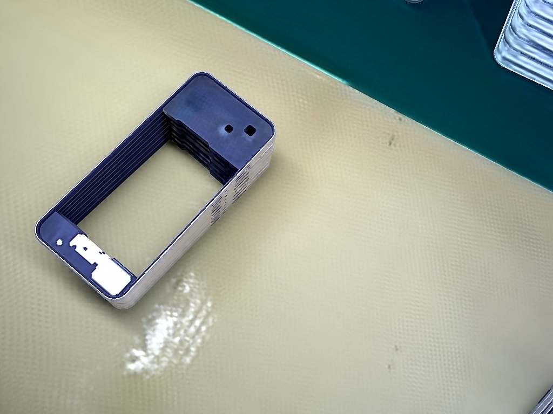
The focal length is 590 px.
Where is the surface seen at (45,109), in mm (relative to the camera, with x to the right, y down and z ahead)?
(-183, -77, 465)

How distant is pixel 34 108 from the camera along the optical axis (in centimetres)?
46.5

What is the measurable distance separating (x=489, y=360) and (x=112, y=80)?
0.366 meters

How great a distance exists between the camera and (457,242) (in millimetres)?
465

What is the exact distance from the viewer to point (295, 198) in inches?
18.21

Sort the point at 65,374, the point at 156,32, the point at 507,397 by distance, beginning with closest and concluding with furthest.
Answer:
1. the point at 65,374
2. the point at 507,397
3. the point at 156,32

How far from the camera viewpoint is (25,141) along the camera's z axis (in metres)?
0.455

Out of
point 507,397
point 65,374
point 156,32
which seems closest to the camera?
point 65,374

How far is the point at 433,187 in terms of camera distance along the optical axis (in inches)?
18.84

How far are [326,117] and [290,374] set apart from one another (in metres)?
0.210

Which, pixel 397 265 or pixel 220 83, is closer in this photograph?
pixel 220 83

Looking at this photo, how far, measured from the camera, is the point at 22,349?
403mm

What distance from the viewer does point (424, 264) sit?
0.455 meters

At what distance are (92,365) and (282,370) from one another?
13.1 centimetres

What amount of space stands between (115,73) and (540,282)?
0.380 m

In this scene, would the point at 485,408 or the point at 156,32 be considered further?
the point at 156,32

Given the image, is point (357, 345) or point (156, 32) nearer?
point (357, 345)

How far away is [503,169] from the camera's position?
491 mm

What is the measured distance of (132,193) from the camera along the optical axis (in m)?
0.449

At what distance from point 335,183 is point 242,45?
146 mm

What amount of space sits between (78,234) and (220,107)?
5.15 inches

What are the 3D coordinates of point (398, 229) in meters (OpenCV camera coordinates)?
(0.096, 0.018, 0.463)

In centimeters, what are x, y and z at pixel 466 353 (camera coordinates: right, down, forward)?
(14.1, 10.9, 43.5)
